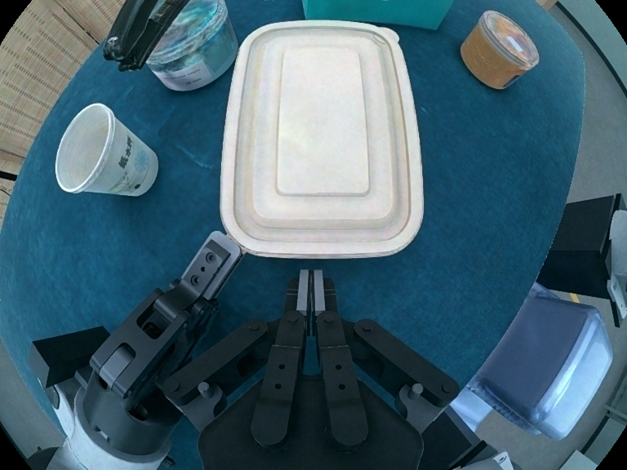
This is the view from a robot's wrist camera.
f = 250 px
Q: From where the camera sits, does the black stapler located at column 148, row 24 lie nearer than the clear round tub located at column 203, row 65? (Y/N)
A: Y
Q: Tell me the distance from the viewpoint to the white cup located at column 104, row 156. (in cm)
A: ~13.0 centimeters
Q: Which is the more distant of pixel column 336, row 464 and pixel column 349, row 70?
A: Pixel column 349, row 70
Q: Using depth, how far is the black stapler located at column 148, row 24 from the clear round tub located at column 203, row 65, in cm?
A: ~7.1 centimeters
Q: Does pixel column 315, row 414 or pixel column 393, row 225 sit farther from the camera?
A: Pixel column 393, row 225
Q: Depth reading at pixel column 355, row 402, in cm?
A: ~7.4 centimeters
